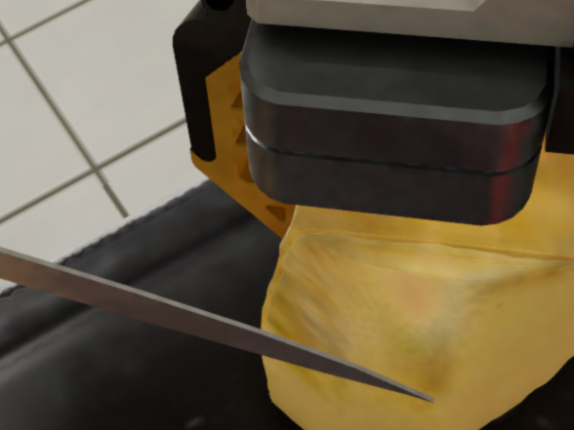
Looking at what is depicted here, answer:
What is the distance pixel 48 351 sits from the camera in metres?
0.308

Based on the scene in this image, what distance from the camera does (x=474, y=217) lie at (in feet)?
0.509

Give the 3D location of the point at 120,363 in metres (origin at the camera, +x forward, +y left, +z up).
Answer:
(0.305, 0.048, -0.043)

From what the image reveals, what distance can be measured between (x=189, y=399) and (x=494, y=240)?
0.120 m

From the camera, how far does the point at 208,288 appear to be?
31.6cm

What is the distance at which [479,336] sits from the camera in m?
0.214

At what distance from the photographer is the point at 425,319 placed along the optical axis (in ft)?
0.699

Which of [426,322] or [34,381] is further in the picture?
[34,381]

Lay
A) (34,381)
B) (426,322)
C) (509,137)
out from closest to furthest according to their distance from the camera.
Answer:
1. (509,137)
2. (426,322)
3. (34,381)

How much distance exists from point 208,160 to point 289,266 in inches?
1.41

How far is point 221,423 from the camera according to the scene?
0.294 meters

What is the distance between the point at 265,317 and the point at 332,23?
0.115 m

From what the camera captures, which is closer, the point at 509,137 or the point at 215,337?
the point at 509,137

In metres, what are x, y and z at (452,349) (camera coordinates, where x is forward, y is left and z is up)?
(0.216, -0.033, -0.027)

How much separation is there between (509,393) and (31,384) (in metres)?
0.136

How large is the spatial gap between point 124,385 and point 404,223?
0.122 meters

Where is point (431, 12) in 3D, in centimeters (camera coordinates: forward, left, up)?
(14.1, -1.9, 2.6)

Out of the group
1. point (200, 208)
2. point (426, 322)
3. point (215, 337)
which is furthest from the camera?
point (200, 208)

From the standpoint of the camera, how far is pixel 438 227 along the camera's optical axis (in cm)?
21.0

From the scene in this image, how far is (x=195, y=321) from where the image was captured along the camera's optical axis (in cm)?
16.2

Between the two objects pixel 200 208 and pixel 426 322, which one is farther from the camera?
pixel 200 208

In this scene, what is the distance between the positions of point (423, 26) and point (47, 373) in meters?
0.195

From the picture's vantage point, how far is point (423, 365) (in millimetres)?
222
